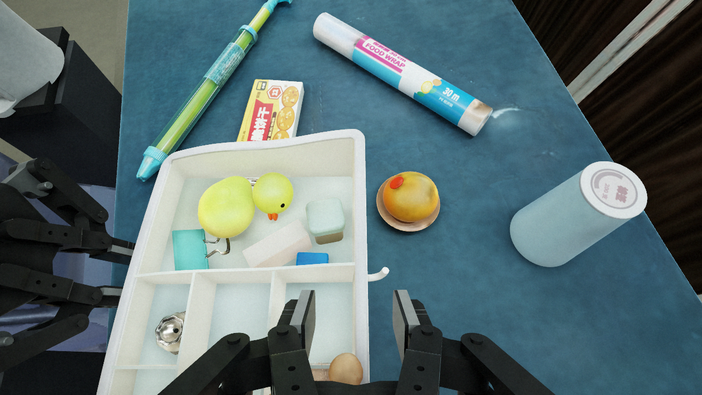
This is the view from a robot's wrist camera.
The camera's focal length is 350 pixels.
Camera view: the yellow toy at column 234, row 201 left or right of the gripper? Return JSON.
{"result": "left"}
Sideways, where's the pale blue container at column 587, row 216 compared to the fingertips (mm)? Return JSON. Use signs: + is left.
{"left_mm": -226}
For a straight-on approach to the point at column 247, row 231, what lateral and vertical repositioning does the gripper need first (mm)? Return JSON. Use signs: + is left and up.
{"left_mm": 80, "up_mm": 18}
